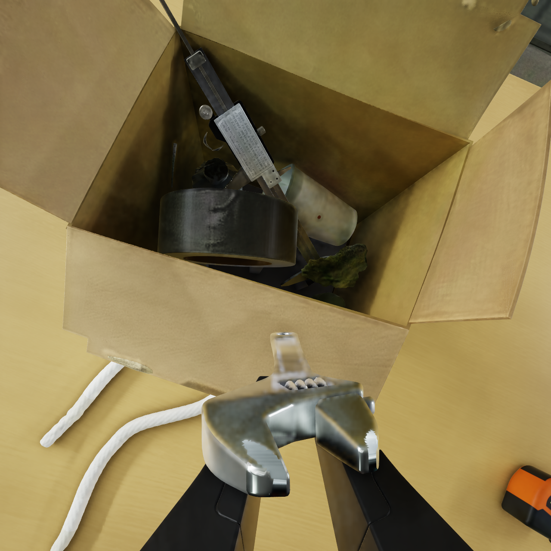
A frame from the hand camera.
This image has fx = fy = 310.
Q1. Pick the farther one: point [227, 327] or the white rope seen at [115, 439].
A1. white rope seen at [115, 439]

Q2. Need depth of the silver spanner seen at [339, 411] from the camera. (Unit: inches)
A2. 3

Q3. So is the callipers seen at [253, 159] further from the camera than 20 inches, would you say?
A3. No.

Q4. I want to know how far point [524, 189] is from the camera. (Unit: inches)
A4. 7

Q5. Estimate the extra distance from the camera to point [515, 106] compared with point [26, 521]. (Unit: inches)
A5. 7

